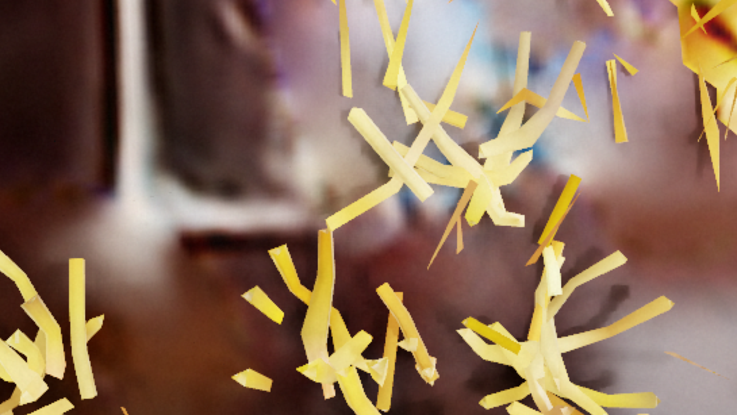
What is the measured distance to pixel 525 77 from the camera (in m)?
0.114

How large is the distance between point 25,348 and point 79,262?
0.040 feet

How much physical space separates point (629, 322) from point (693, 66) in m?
0.037

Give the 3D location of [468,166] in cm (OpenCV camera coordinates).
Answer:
(1.4, -0.6, 11.7)

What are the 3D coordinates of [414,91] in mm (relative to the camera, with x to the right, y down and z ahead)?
(6, -16, 118)

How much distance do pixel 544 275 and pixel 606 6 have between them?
0.119ft

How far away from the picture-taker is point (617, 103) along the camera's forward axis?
0.385 ft

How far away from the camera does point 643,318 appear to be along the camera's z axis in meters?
0.109

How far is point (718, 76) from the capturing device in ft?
0.384

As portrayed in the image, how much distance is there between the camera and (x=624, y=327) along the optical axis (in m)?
0.111

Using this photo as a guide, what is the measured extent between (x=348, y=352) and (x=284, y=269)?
0.013 m

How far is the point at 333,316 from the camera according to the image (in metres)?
0.115

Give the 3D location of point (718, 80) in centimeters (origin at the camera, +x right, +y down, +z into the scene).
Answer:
(4.8, -1.7, 11.7)

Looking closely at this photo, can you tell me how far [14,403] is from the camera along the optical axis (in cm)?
11.5

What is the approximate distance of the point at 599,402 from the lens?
0.112m

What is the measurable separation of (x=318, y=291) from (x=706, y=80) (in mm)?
61

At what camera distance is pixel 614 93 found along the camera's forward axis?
11.8 cm

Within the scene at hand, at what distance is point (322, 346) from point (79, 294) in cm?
3.2
